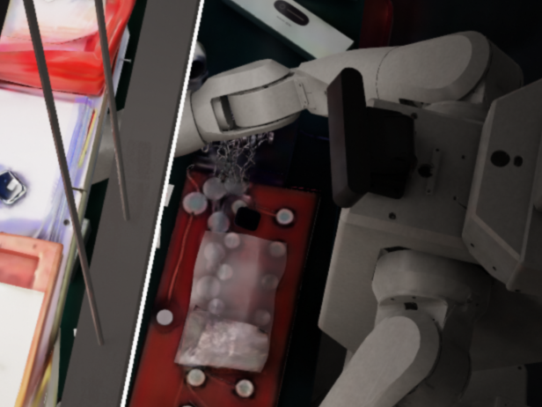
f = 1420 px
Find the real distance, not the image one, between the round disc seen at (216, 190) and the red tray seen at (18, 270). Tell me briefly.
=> Close to 77 cm.
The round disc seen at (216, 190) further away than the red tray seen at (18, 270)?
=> Yes
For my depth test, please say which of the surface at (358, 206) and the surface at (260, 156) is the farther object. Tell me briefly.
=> Probably the surface at (260, 156).
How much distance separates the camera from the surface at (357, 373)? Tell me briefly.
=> Roughly 182 cm from the viewpoint.
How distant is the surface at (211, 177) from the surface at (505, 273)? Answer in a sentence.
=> I'd say 104 cm.
